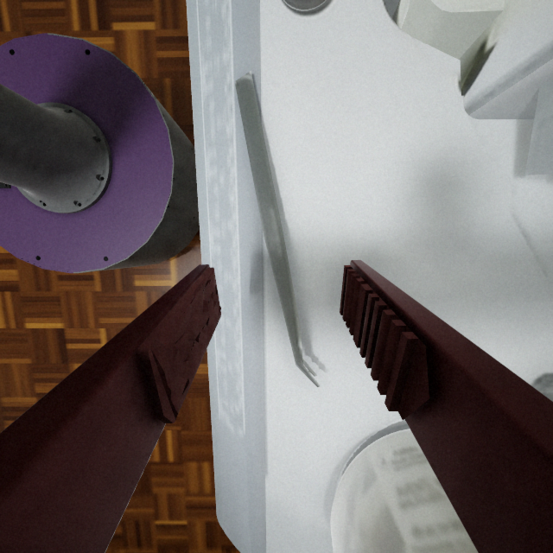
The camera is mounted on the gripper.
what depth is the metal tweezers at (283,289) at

Roughly 3.9 inches.

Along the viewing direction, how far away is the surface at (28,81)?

Roughly 19.6 inches.

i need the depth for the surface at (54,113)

Roughly 17.9 inches.

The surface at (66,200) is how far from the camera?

Roughly 19.9 inches.

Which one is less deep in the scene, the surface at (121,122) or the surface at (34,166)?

The surface at (34,166).

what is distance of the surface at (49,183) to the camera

Roughly 17.8 inches.

